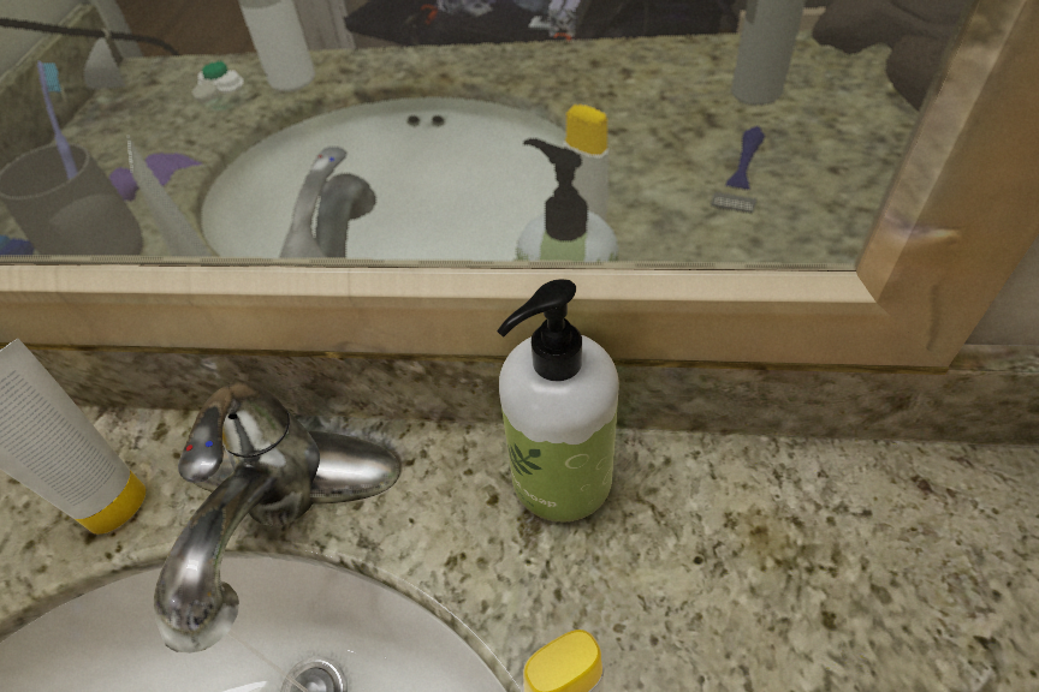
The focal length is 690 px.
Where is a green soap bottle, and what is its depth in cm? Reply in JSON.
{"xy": [538, 422], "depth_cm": 36.4}
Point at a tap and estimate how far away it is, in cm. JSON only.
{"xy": [242, 483], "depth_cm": 41.6}
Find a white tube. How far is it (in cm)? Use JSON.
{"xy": [34, 406], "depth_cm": 40.1}
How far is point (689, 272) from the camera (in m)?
0.38
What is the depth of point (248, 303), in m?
0.43
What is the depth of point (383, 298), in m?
0.41
